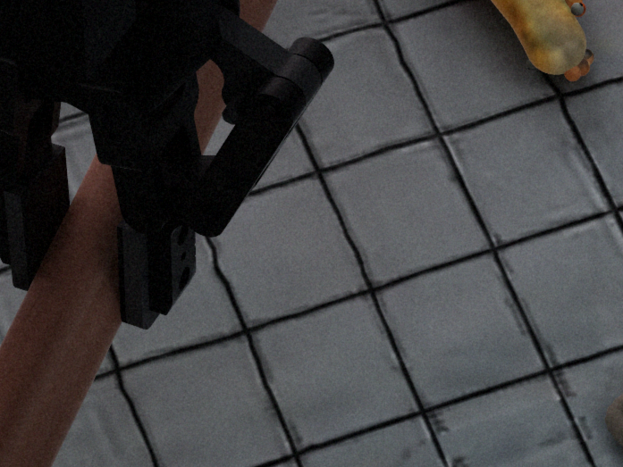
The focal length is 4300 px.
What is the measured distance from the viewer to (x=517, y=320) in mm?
1247

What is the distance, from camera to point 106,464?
1.23 meters

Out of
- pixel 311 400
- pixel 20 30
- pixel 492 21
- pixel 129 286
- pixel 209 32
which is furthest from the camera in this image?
pixel 492 21

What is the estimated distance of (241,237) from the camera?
4.188 ft

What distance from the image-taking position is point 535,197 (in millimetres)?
1274

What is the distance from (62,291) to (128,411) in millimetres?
116

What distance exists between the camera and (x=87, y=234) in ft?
3.73

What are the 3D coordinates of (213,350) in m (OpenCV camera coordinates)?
(-0.029, 0.034, 1.252)

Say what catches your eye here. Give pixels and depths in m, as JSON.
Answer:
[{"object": "wooden stick", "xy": [12, 391], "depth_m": 1.121}]

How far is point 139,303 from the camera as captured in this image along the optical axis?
1134 millimetres

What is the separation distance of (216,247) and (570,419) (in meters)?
0.12

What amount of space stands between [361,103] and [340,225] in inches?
1.81

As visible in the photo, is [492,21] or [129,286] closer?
[129,286]

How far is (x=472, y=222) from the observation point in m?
1.27

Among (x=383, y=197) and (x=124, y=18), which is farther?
(x=383, y=197)

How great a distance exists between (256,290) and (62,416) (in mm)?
151

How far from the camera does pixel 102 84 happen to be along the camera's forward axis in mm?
1074

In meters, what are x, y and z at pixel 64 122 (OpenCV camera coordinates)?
(-0.075, -0.034, 1.308)
